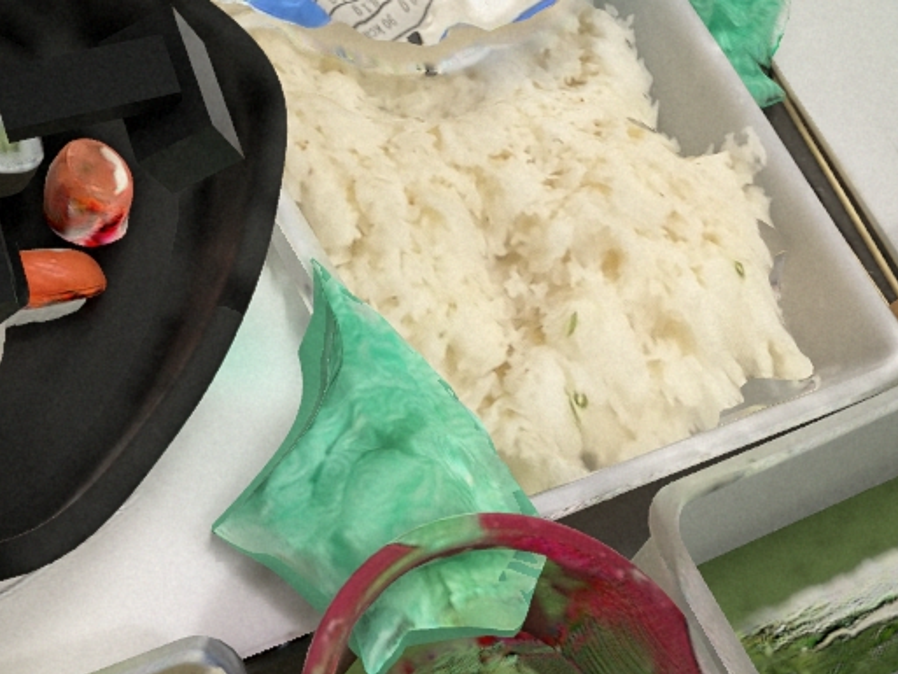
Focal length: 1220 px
Looking at this photo, what's the depth of the salmon sushi at pixel (105, 191)?
[A] 50.9 cm
[B] 12.4 cm
[C] 6.1 cm
[D] 25.1 cm
[A]
What would you say the width of the salmon sushi at pixel (105, 191) is?
[A] 2.6 cm
[B] 1.8 cm
[C] 1.2 cm
[D] 3.7 cm
[D]
